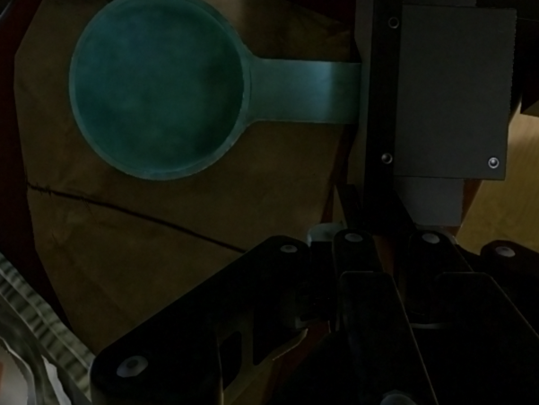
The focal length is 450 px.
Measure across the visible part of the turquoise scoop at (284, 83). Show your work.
Real span ≈ 16.1 cm
Edge pixels: (69, 69), (510, 98)
Apparent span = sqrt((510 - 69)^2 + (98 - 69)^2) = 442 px
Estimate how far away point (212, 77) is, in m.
0.194
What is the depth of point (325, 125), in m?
0.218
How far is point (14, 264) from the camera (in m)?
0.218
